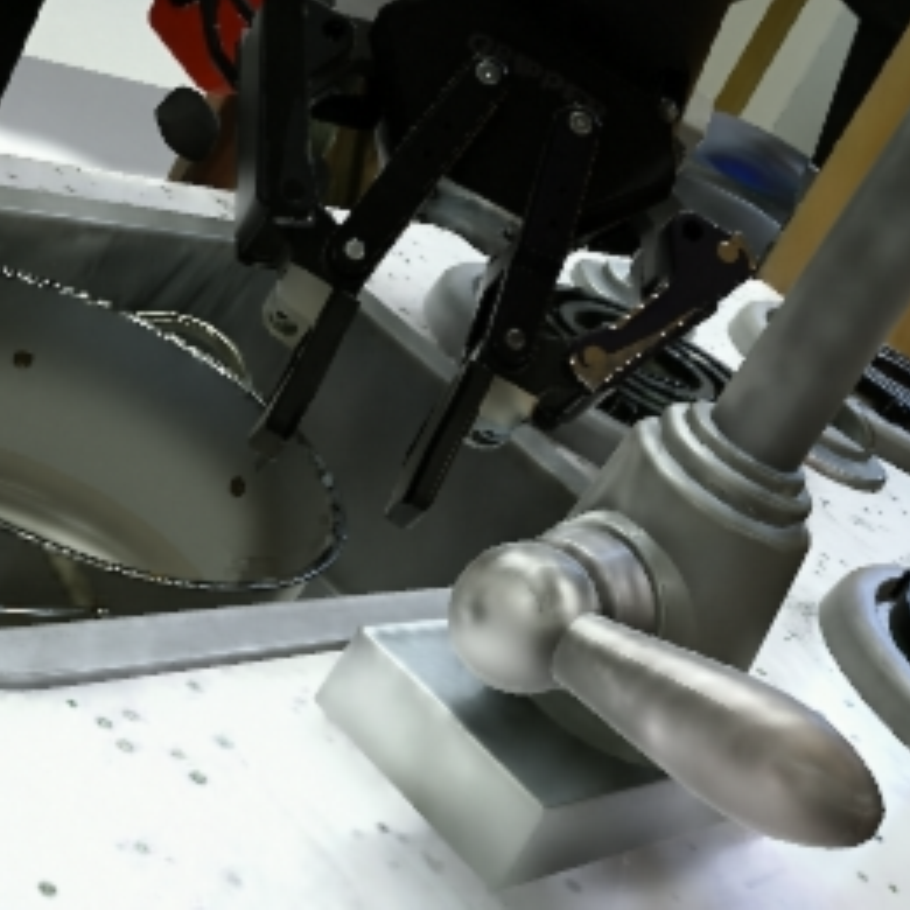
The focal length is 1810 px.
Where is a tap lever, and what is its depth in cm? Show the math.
Position in the image: (596, 649)
Opposite edges: (469, 565), (881, 794)
Size in the image = sqrt((881 - 469)**2 + (794 - 565)**2) = 471 px
Real size ~ 7.4 cm
Depth = focal length * real size / size in the image = 1810 * 7.4 / 471 = 28.4 cm
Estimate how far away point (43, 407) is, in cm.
46.4
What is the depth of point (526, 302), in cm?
41.7
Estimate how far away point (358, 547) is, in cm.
52.0
